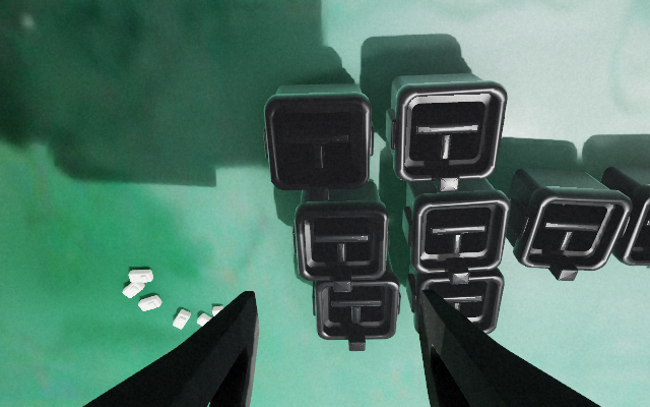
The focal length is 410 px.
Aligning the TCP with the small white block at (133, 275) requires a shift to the left.
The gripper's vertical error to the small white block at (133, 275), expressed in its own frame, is 2.5 centimeters down.
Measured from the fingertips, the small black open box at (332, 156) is 4.9 centimeters away.
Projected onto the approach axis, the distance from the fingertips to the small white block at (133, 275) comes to 4.4 centimeters.
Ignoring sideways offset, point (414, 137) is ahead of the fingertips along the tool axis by 4.1 centimeters.
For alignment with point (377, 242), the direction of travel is right.
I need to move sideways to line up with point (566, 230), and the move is 7.6 centimeters right.
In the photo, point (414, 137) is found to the right of the gripper.
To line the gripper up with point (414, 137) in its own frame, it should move 2.5 centimeters right and 3.5 centimeters up.
